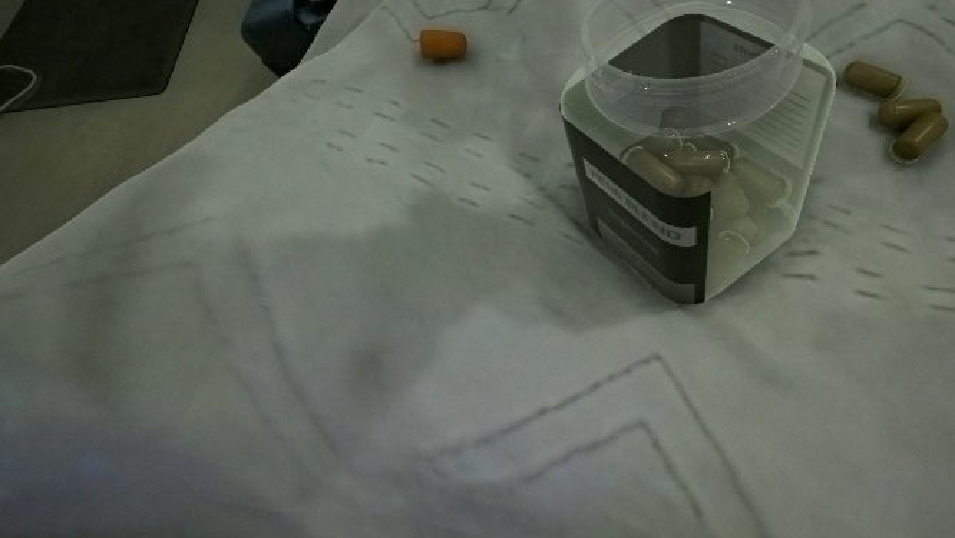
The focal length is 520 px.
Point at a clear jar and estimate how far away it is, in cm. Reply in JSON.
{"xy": [694, 86], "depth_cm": 13.6}
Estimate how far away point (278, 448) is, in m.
0.19
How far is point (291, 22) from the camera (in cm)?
95.0
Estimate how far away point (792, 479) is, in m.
0.17
